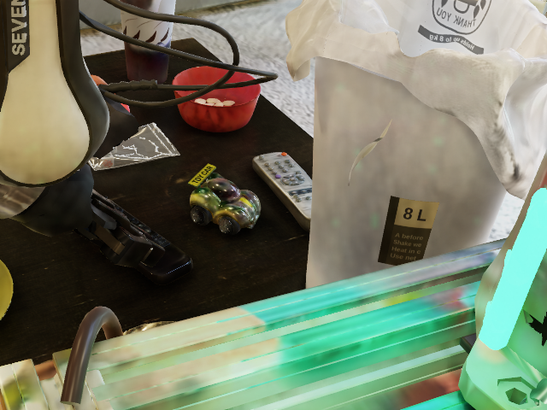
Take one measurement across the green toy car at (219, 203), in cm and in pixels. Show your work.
Actual span ≈ 9.0 cm
Edges: (188, 182), (253, 227)
Span in the image = sqrt((253 - 188)^2 + (227 - 182)^2) = 79 px
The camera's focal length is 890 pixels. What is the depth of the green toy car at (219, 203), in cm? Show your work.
Distance from the camera = focal length * actual span / span in the image = 890 * 9.0 / 79 = 101.4 cm
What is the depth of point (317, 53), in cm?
72.6
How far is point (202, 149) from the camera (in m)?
1.147
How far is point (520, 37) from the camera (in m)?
0.774
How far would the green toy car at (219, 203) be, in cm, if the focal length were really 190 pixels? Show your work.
Distance from the camera = focal length * actual span / span in the image = 190 * 9.0 / 79 = 21.6 cm
